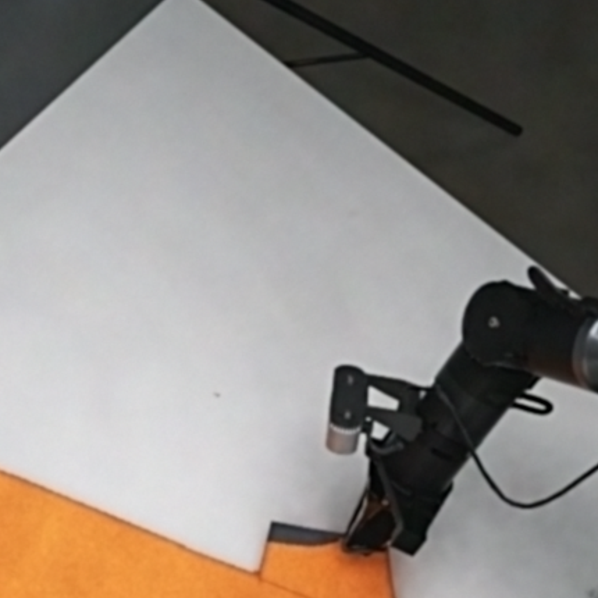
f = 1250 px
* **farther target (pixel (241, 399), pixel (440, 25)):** pixel (440, 25)
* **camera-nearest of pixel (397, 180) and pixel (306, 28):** pixel (397, 180)
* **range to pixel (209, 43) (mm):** 1224
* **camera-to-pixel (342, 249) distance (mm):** 1159
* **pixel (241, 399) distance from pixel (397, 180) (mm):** 268
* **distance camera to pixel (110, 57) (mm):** 1199
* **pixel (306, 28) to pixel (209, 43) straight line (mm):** 967
